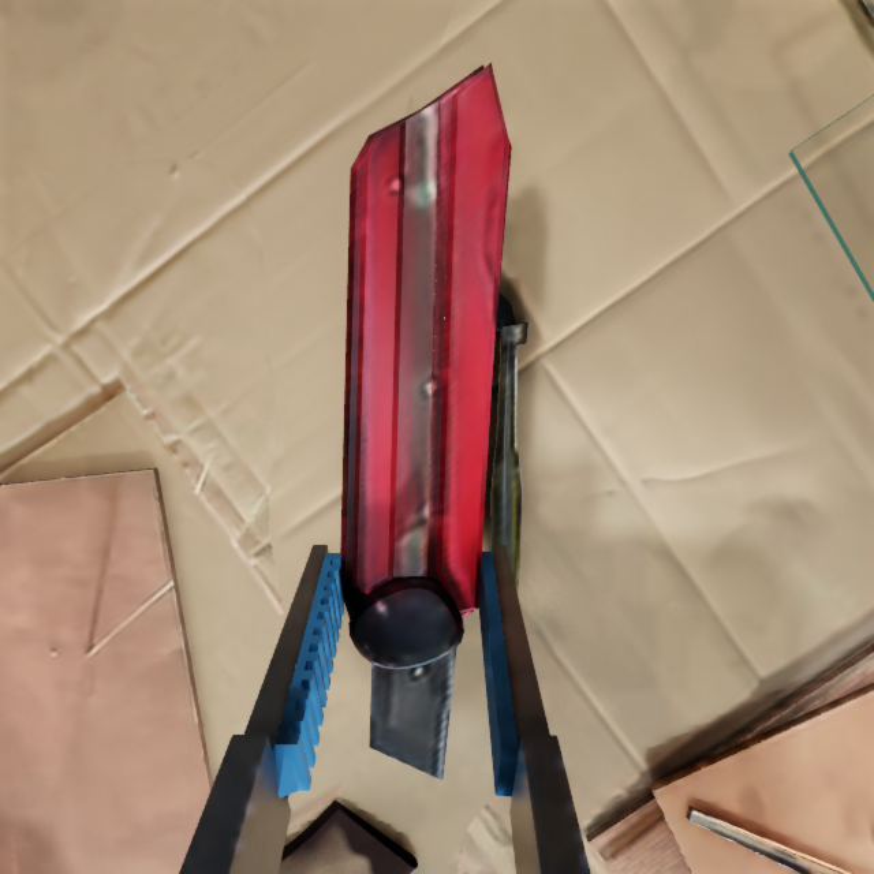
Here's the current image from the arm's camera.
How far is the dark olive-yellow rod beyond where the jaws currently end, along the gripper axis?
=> Approximately 0.073 metres
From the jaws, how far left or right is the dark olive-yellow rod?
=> Right 0.034 metres
